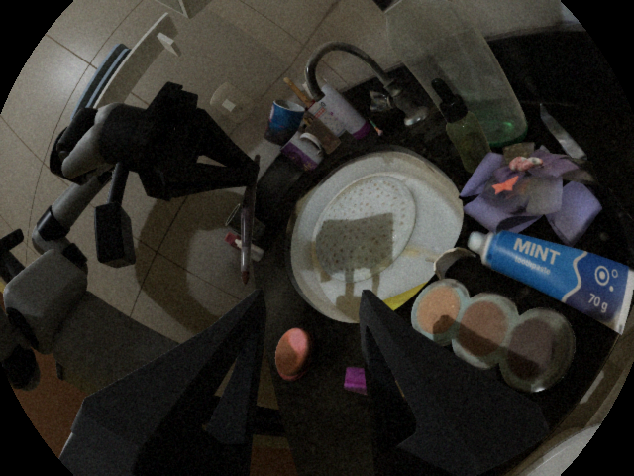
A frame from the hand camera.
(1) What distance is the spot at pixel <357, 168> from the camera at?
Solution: 49.1 centimeters
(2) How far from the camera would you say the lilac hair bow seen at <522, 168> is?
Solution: 11.6 centimeters
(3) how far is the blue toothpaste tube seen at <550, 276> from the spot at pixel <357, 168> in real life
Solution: 44.3 centimeters
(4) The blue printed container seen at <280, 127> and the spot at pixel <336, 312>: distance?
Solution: 41.7 centimeters
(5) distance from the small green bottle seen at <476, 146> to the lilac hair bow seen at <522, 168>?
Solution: 5.7 centimeters
